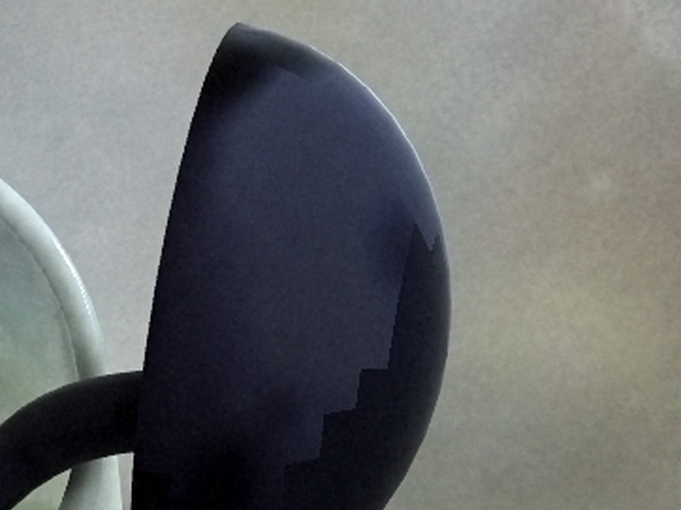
### Depth check: is the black ladle at pixel (288, 232) in front of the spot at pixel (565, 130) from the camera's point of view? Reply YES or NO.
YES

### What's the camera depth reading for the spot at pixel (288, 426)?
50.2 centimeters

### I'm trying to figure out how much farther back the spot at pixel (437, 40) is than the spot at pixel (219, 371). Any idea?
37.6 centimeters

### How far is the spot at pixel (177, 74) from where the picture was taken?
86.9 centimeters

